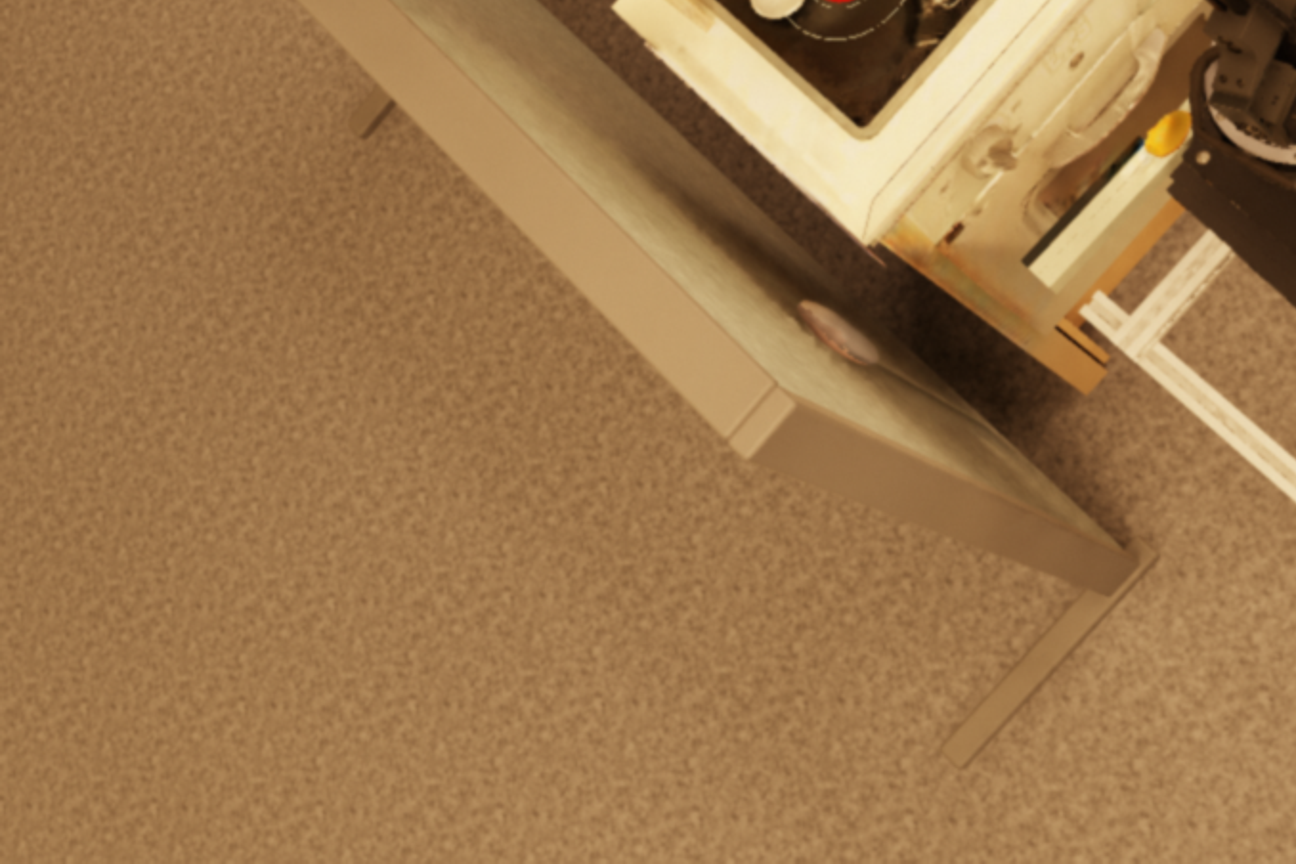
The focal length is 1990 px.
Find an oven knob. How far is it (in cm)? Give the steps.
Position in the image: (993, 153)
Edge pixels: (961, 163), (1012, 143)
Apparent size = sqrt((1012 - 961)^2 + (163 - 143)^2) = 55 px
True size: about 3.9 cm
Distance = focal length * true size / apparent size = 1990 * 3.9 / 55 = 141.1 cm
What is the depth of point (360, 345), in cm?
228.9
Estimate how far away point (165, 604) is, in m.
2.322
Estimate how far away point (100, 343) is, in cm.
244.7
